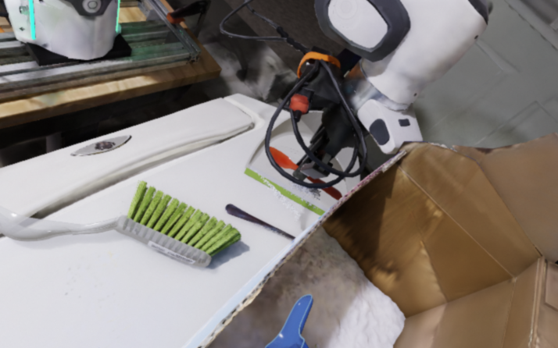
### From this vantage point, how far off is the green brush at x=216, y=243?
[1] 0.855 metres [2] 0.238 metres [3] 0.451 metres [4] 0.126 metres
[3]

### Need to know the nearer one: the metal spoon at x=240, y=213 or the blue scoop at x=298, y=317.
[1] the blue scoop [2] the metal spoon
[1]

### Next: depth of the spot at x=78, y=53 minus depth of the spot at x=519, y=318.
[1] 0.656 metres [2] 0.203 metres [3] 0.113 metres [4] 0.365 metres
[4]

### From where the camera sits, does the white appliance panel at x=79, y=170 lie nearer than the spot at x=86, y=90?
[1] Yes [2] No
[1]

